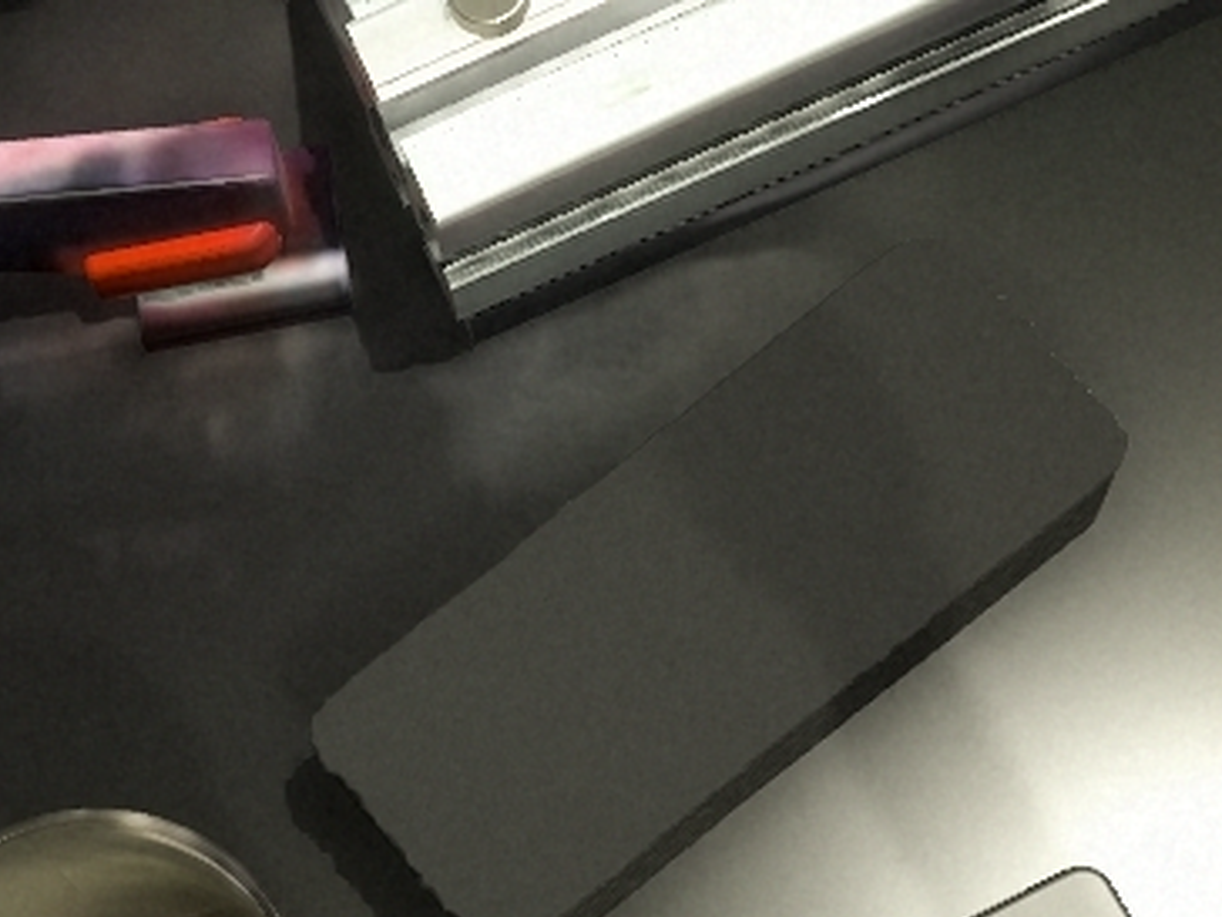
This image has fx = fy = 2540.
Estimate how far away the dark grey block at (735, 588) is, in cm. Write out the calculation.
Actual span ≈ 12.9 cm
Edges: (401, 859), (1043, 341)
Span in pixels = √((1043 - 401)² + (859 - 341)²) = 825 px
Distance = focal length · actual span / span in pixels = 2540 · 12.9 / 825 = 39.7 cm
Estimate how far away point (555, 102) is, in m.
0.393
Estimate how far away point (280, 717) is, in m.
0.433
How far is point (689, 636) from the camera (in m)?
0.394
